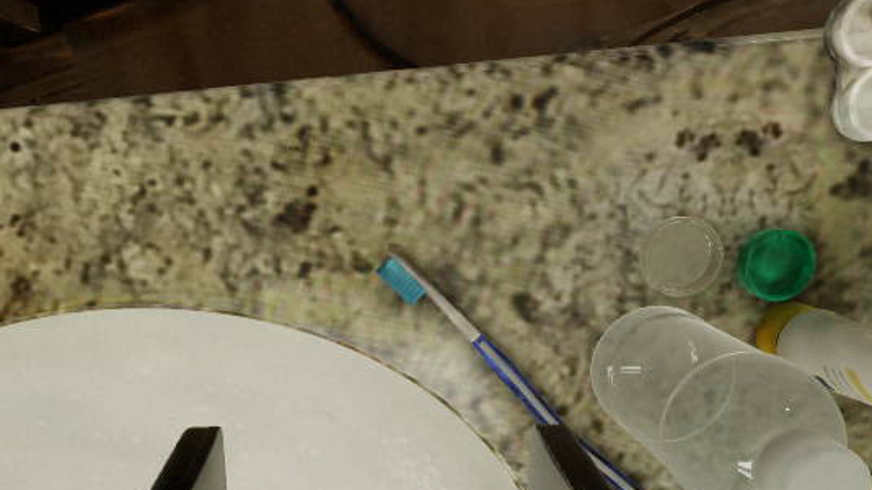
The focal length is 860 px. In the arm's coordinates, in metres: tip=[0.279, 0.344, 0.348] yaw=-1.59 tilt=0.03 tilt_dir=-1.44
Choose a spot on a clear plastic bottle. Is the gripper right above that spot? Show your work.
Clear plastic bottle: pixel (717, 396)
Spot straight below the gripper: (354, 270)
Error right in the image ≈ 0.123 m
Error up in the image ≈ -0.028 m
Image right, in the arm's axes = (cos(yaw), sin(yaw)) = (cos(-1.59), sin(-1.59)) = (-0.019, -1.000)
Image up, in the arm's axes = (-sin(yaw), cos(yaw)) = (1.000, -0.019)
Move = error right · image right + error up · image up = 0.123 · (-0.019, -1.000) + (-0.028) · (1.000, -0.019) = (-0.030, -0.122) m
New position = tip + move = (0.279, 0.344) + (-0.030, -0.122) = (0.249, 0.222) m
Distance to move = √((-0.030)² + (-0.122)²) = 0.126 m
Lined up (within 0.02 m)? 0.126 ≥ 0.02, so no
